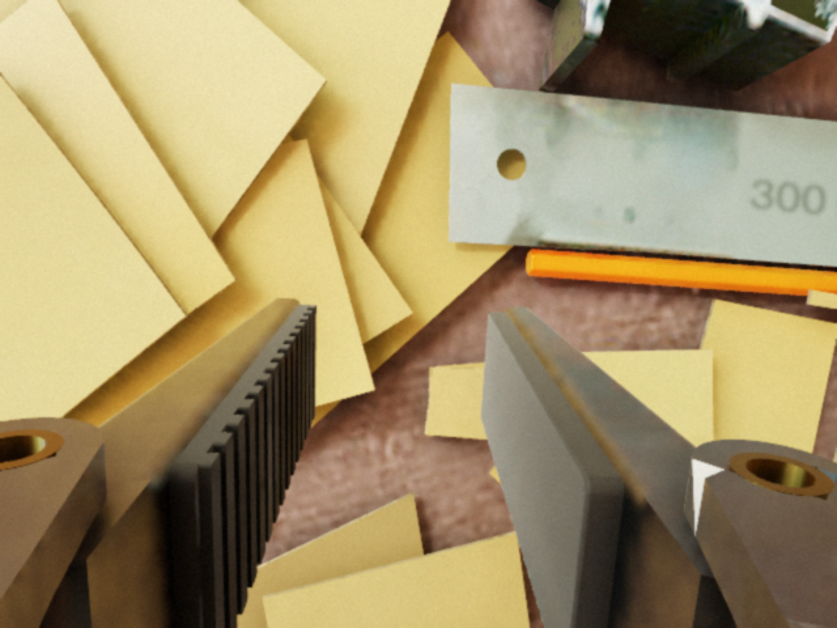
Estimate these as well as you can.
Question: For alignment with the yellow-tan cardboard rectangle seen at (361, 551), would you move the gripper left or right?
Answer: left

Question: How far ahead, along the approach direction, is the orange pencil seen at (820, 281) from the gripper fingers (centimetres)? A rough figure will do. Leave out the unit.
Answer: 6

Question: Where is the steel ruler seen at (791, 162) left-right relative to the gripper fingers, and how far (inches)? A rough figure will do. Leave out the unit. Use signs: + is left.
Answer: -4

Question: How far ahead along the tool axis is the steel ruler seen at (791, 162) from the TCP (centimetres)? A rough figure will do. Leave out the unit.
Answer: 6

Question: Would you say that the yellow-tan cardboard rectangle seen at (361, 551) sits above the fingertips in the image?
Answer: No

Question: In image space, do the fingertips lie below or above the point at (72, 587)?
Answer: Above

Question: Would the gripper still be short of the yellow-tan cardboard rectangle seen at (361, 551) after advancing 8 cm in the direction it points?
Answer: No

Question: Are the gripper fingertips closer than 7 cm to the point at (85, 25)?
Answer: No

